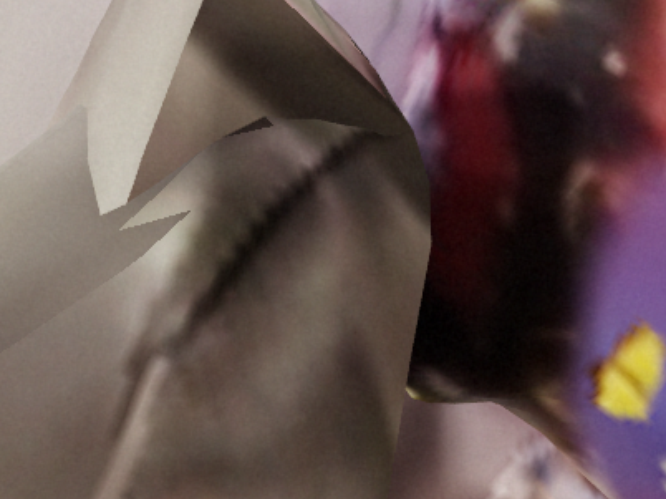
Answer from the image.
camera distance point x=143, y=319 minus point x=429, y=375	-0.07 metres
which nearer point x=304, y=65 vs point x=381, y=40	point x=304, y=65
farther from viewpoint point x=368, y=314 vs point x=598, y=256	point x=598, y=256
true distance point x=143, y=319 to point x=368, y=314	0.03 metres
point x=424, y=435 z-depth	0.25 metres
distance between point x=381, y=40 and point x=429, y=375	0.05 metres
